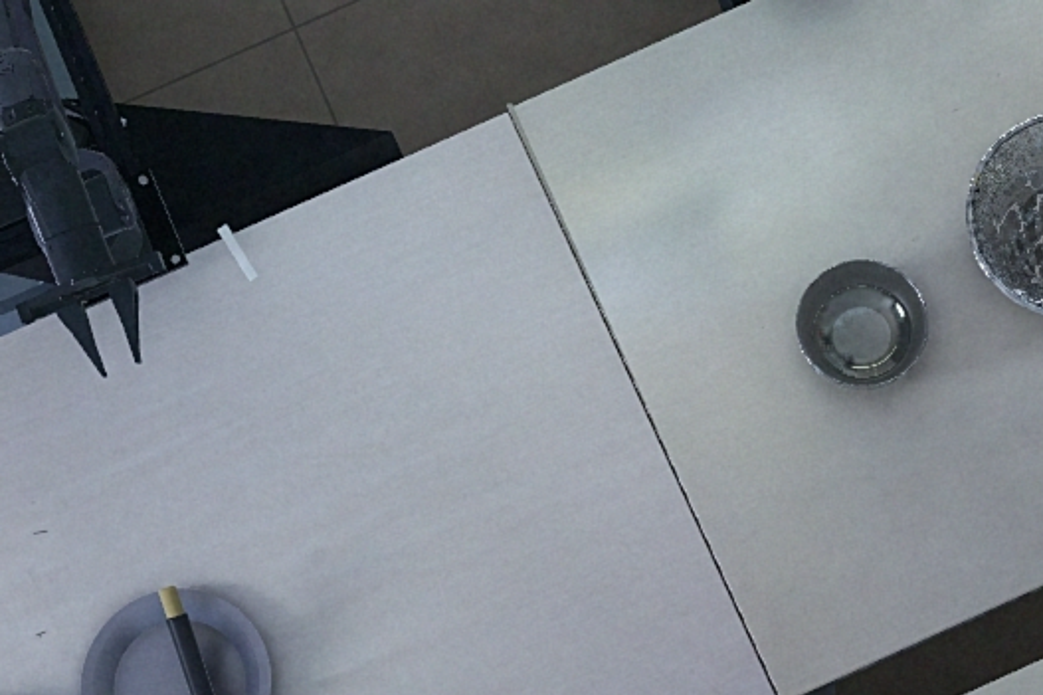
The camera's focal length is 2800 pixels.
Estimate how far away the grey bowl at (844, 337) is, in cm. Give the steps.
True size ≈ 13.7 cm
Edge pixels: (815, 371), (909, 277)
Apparent size = sqrt((909 - 815)^2 + (371 - 277)^2) = 133 px
Depth = focal length * true size / apparent size = 2800 * 13.7 / 133 = 288.4 cm
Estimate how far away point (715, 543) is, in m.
2.858
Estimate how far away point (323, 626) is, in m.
2.873
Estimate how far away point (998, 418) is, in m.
2.869
